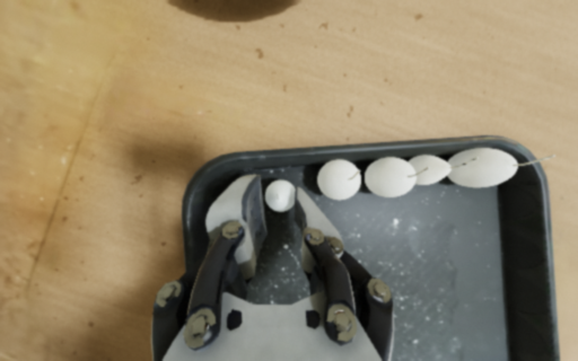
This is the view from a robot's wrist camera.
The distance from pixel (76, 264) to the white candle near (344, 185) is 9.7in.
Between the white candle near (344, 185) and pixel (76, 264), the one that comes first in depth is the white candle near (344, 185).
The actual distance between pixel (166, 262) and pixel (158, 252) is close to 0.5in.
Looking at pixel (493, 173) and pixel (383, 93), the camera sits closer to pixel (493, 173).
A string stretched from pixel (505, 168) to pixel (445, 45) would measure 4.9in.
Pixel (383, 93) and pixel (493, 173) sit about 4.0in from each other.
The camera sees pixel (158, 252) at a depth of 6.1in.
